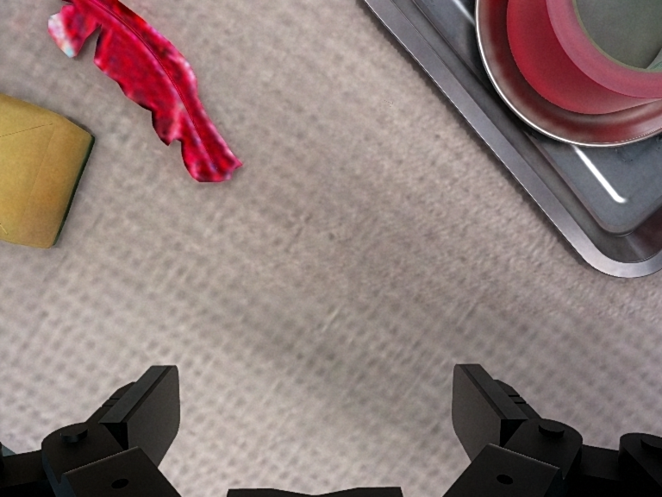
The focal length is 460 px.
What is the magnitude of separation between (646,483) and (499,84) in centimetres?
20.3

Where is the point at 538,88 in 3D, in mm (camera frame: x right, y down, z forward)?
(111, -86, 245)

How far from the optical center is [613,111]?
0.247 m

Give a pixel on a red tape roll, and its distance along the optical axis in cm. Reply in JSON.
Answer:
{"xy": [607, 87], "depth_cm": 20.6}

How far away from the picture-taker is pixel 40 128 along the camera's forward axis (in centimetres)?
22.5

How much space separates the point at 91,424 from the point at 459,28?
24.8 cm

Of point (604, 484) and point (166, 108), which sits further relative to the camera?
point (166, 108)

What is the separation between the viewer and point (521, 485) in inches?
2.85

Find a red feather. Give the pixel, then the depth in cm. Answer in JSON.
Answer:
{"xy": [121, 42], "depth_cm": 24.4}

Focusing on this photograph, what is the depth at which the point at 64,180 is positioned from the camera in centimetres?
24.5

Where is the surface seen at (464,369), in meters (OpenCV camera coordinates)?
(0.039, 0.035, 0.134)

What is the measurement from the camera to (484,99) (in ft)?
0.808

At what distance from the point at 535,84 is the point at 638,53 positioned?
0.200ft

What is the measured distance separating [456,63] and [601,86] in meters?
0.072

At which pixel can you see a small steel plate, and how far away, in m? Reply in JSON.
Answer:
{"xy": [542, 114], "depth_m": 0.249}

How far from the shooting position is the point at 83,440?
0.094 metres

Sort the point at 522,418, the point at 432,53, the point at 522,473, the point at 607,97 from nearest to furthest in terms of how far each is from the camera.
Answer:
the point at 522,473, the point at 522,418, the point at 607,97, the point at 432,53

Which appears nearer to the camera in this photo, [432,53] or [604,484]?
[604,484]

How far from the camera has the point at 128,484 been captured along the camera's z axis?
0.237 feet

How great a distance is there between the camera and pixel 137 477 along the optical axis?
0.074 meters
